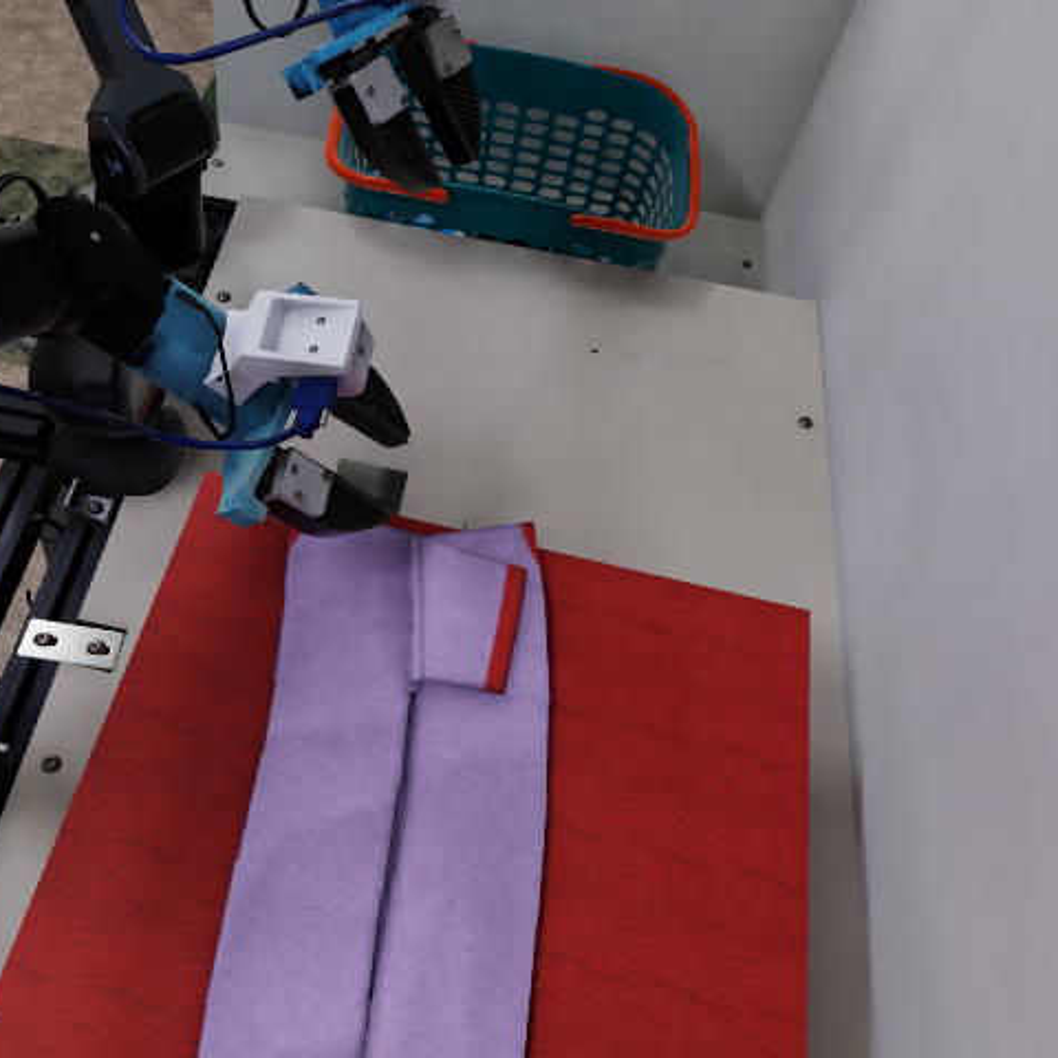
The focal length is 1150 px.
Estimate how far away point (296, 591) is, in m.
0.775
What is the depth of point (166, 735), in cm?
71.6
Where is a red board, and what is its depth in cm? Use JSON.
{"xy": [706, 935], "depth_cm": 68.0}
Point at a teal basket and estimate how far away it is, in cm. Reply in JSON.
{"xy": [483, 214], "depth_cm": 114.1}
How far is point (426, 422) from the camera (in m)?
1.022
